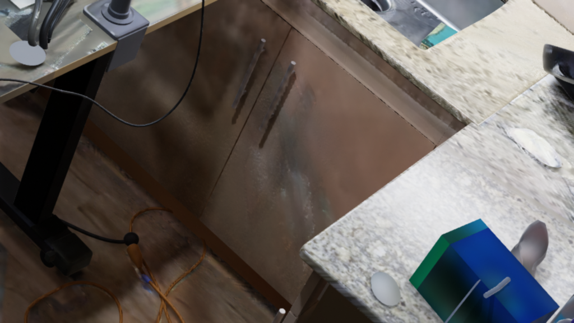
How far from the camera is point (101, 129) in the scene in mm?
3110

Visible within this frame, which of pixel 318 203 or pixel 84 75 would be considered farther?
pixel 318 203

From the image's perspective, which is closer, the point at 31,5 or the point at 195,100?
the point at 31,5

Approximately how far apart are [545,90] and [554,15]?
285 mm

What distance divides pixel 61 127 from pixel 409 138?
0.739 meters

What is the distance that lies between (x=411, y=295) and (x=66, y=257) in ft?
3.444

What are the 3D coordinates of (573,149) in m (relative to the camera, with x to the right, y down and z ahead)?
(0.570, -0.024, 2.462)

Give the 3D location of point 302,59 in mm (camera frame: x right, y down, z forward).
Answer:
(33, -217, 2628)

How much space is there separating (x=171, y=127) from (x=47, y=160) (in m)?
0.356

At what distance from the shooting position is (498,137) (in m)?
2.397

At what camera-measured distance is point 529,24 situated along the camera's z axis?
2.741 metres

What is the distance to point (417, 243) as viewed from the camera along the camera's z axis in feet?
6.866

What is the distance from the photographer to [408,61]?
96.99 inches

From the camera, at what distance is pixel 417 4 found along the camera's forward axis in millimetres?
2928

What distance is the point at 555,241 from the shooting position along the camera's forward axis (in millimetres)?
2233

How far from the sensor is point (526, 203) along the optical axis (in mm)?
2280

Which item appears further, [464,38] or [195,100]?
[195,100]

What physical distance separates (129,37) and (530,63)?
0.925m

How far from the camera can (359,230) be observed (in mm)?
2063

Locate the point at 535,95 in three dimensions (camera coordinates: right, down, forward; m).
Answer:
(0.511, -0.137, 2.550)

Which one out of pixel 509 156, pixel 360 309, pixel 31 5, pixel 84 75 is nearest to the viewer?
pixel 360 309

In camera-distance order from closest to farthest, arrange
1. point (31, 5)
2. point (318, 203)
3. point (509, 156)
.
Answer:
point (31, 5)
point (509, 156)
point (318, 203)

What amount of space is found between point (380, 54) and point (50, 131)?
741 millimetres
